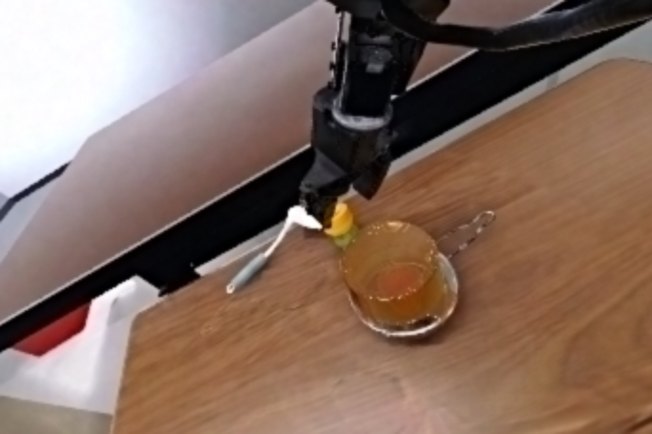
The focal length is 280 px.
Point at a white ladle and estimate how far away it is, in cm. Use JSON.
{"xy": [298, 214], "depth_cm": 36.9}
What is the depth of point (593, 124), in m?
0.310
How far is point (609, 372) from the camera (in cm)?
18.9
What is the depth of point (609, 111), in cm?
31.3
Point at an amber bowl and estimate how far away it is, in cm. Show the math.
Position in the image: (399, 282)
Endpoints: (372, 224), (415, 321)
Apparent size = √((415 - 372)² + (321 - 224)²) = 106 px
Physical size ≈ 8.8 cm
Depth = focal length × physical size / apparent size = 280 × 8.8 / 106 = 23.2 cm
